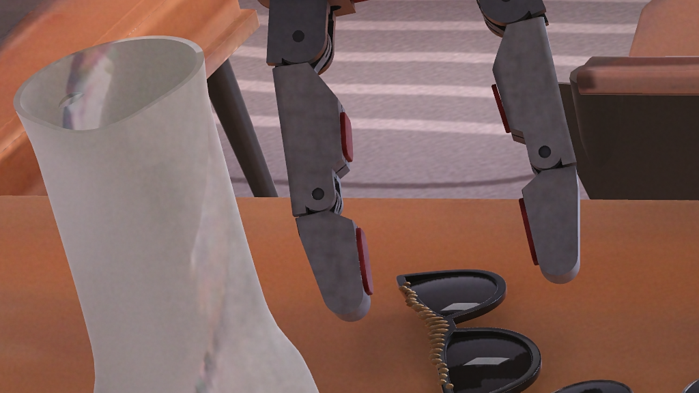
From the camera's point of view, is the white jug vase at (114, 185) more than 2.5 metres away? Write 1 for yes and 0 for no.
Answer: 0
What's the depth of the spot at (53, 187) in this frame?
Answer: 1.17 metres
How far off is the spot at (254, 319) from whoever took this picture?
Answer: 1.20 metres
